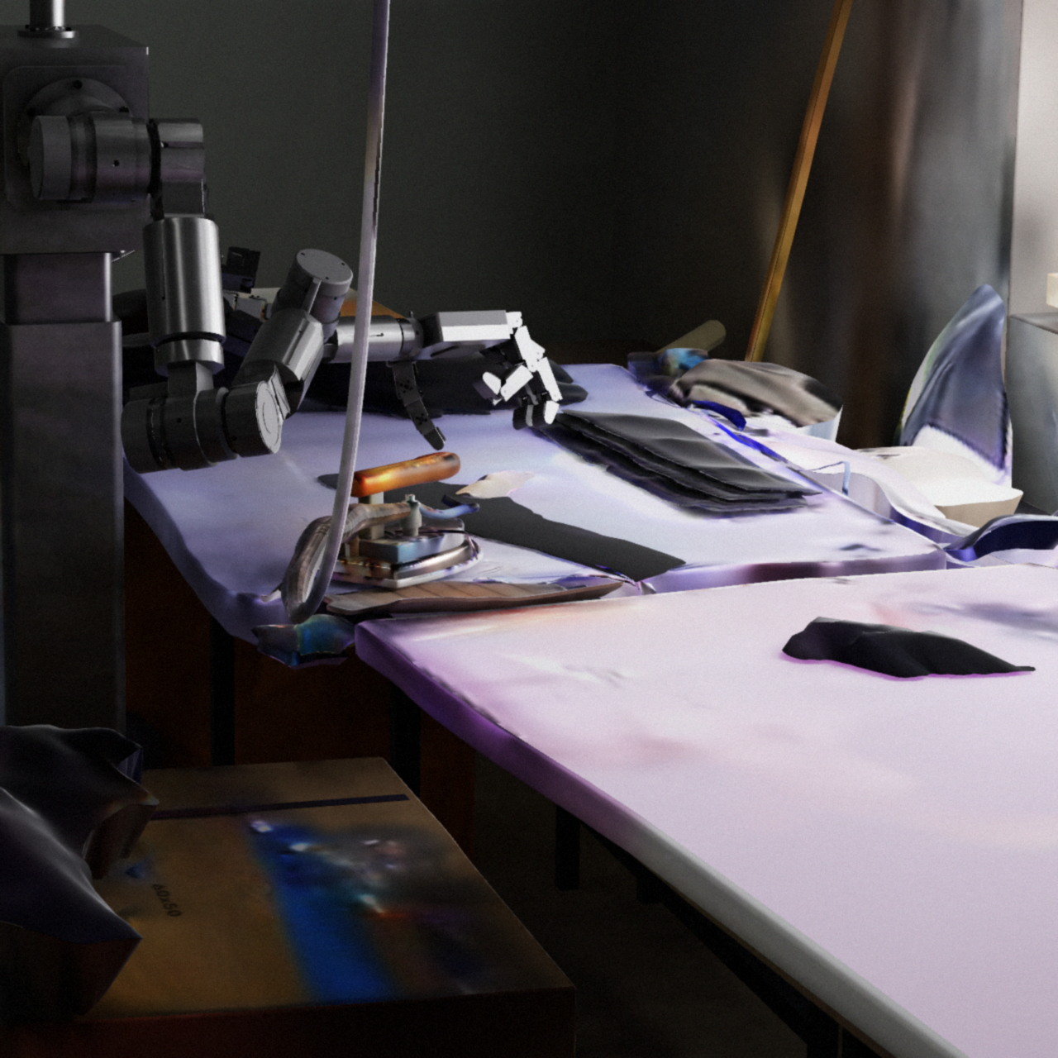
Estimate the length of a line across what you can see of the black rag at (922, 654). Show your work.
Real size ≈ 23.8 cm
Edge pixels: (791, 636), (1033, 670)
Size in pixels = √((1033 − 791)² + (670 − 636)²) = 244 px
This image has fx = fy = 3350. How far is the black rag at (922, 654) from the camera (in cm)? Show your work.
Distance from the camera = focal length × real size / size in pixels = 3350 × 23.8 / 244 = 326.8 cm
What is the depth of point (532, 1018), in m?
3.03
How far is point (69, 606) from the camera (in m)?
3.85
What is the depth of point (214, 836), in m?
3.45
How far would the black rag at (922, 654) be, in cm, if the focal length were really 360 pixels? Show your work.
Distance from the camera = focal length × real size / size in pixels = 360 × 23.8 / 244 = 35.1 cm
